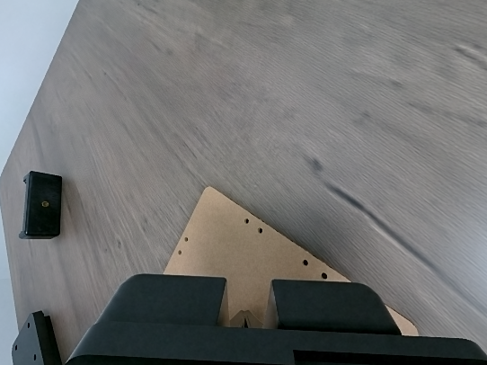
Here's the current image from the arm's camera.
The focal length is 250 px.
### Work out how long the black bracket is. (in m)
approximately 0.084 m

